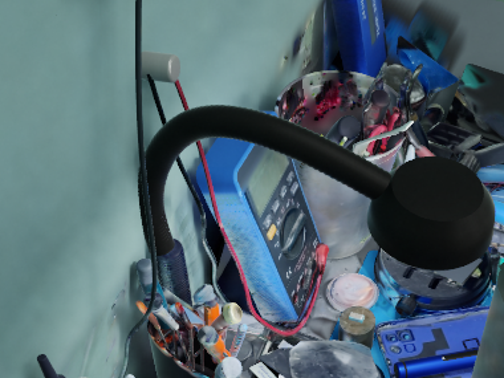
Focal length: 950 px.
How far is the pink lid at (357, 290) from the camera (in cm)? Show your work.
Real size ~ 4.7 cm
Edge pixels: (326, 294), (377, 289)
Size in the image = sqrt((377 - 326)**2 + (294 - 289)**2) = 51 px
Distance = focal length * real size / size in the image = 950 * 4.7 / 51 = 87.5 cm
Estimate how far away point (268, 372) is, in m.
0.78
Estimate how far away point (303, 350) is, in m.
0.80
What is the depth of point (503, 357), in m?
0.38
